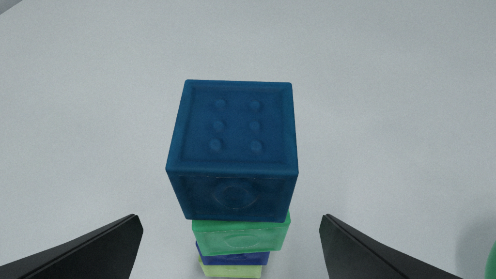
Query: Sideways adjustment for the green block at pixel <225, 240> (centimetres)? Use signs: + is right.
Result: -0.6
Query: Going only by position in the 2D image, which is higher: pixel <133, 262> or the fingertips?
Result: the fingertips
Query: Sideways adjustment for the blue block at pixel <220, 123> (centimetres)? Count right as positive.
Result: -0.5
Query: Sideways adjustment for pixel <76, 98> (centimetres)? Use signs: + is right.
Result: -23.9
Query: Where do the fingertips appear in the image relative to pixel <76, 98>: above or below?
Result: below
